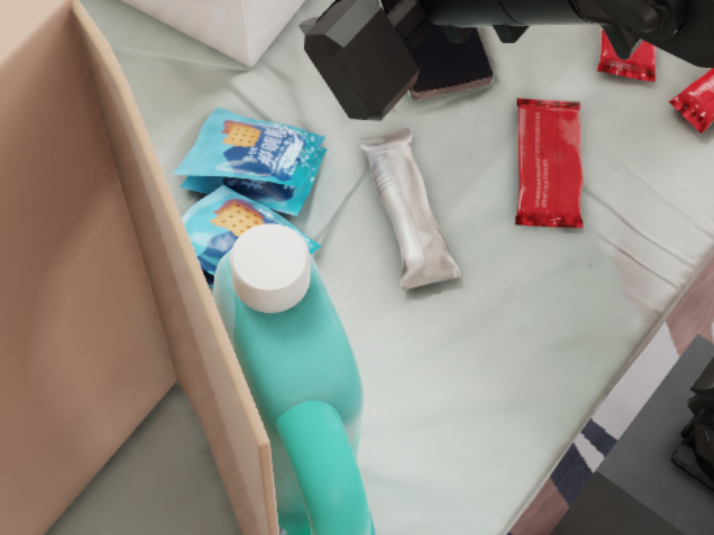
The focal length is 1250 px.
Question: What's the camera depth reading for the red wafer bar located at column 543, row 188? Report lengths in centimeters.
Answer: 102.8

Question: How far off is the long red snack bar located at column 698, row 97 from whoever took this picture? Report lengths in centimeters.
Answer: 105.7

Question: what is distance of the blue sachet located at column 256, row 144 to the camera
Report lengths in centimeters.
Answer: 100.8

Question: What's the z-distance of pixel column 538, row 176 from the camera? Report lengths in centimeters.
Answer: 103.3

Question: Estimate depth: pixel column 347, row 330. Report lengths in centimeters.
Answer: 97.7

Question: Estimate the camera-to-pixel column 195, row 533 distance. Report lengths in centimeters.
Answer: 90.3

